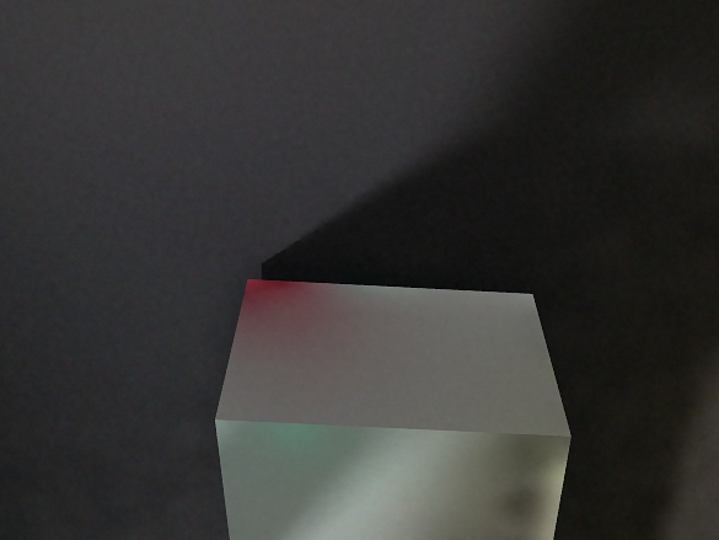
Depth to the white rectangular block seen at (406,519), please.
about 84 millimeters
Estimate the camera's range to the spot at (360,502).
about 83 millimeters
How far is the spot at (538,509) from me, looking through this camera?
about 83 millimeters
